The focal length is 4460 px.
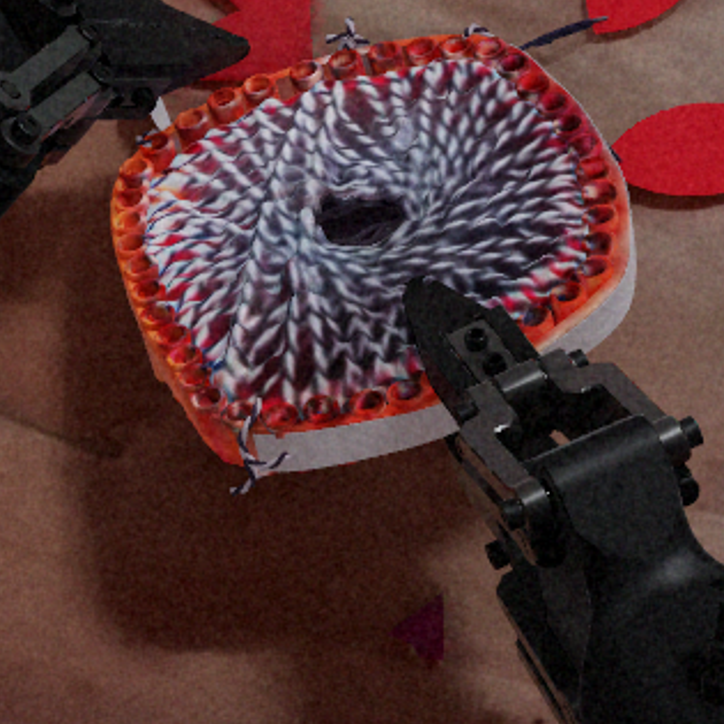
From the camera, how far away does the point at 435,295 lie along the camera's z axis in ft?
3.27

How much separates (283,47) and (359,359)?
0.13m

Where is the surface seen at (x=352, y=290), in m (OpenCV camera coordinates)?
(-0.002, -0.016, 1.008)

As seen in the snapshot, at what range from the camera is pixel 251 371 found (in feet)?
3.28

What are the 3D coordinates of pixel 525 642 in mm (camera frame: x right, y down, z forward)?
(35, 60, 958)

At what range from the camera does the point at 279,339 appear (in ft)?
3.30

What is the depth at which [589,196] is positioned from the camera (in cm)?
102.1

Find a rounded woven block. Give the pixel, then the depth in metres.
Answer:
(288, 251), 1.023 metres

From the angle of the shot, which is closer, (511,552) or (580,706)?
(580,706)

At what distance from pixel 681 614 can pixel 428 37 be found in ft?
0.74

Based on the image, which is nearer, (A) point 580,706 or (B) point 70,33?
(A) point 580,706

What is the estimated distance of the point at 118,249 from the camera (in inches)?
40.87

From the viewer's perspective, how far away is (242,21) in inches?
43.29

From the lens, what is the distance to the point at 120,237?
1.04m

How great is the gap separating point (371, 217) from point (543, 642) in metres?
0.13

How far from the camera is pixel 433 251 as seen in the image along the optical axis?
39.77 inches

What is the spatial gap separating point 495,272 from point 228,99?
103mm
